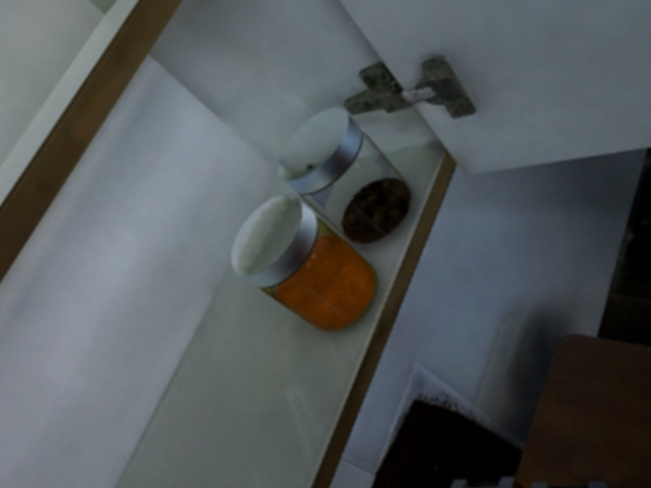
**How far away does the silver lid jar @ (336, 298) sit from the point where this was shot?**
39.0 cm

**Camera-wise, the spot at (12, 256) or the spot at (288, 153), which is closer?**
the spot at (12, 256)

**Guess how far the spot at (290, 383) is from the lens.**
42.7 cm

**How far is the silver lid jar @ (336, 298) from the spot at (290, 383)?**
10.5 cm

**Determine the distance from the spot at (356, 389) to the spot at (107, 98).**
29.4 cm

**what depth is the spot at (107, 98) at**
24.4 cm

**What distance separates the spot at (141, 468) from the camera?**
49.2 cm

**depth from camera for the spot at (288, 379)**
43.1 cm

